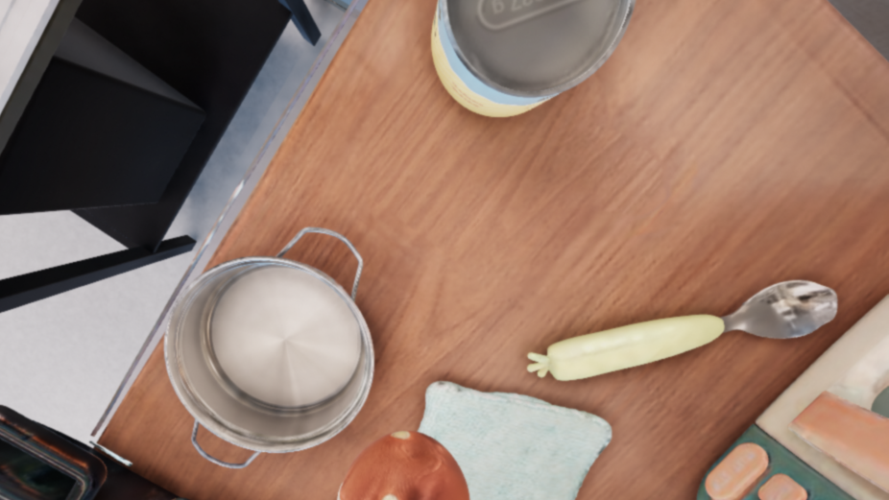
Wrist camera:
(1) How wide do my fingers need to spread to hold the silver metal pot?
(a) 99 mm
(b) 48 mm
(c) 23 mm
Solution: (a)
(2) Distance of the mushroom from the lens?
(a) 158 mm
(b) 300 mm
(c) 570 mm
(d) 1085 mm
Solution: (a)
